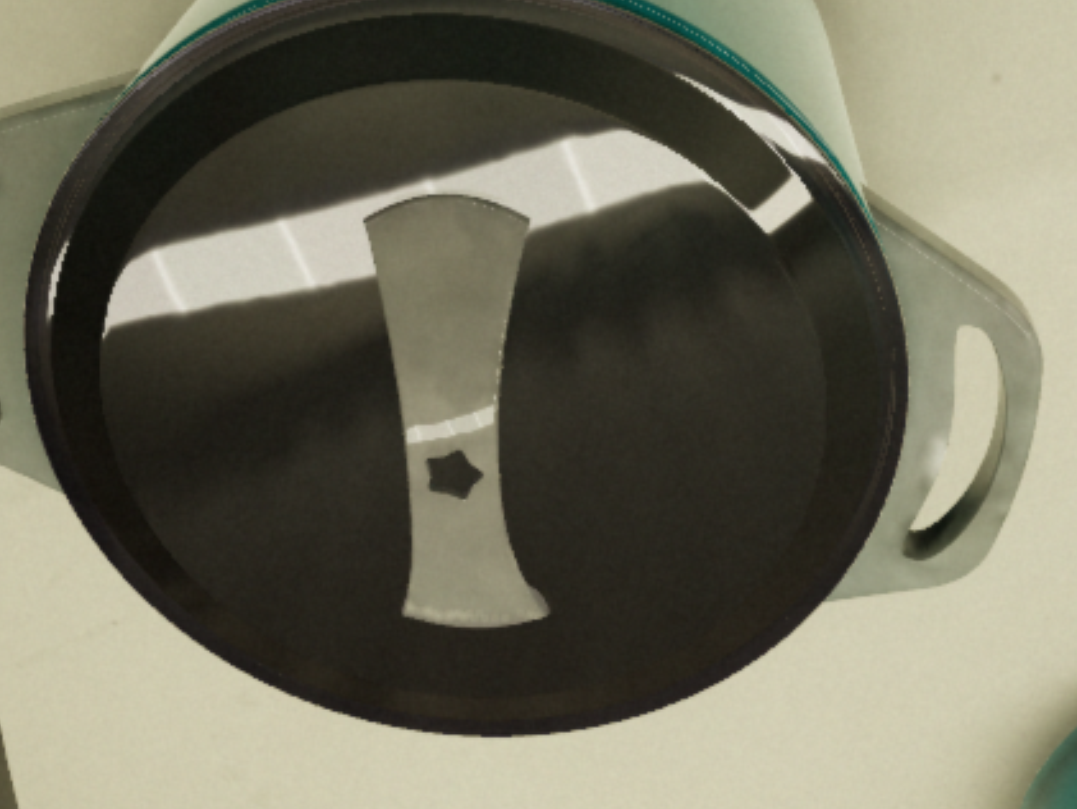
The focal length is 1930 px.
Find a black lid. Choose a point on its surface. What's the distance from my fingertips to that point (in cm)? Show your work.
Where the fingertips would meet: pixel (561, 702), depth ≈ 16.4 cm
Black lid: pixel (507, 290), depth ≈ 22.8 cm
Ahead = object depth - fingertip depth = 22.8 - 16.4 = 6.4 cm
Right of the fingertips ≈ -1.0 cm
Down from the fingertips ≈ -3.8 cm
Straight-line distance = √(ahead² + right² + down²) = √(6.4² + (-1.0)² + (-3.8)²) = 7.5 cm
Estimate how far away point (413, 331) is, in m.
0.229
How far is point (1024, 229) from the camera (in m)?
0.331
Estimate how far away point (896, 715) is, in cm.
38.9
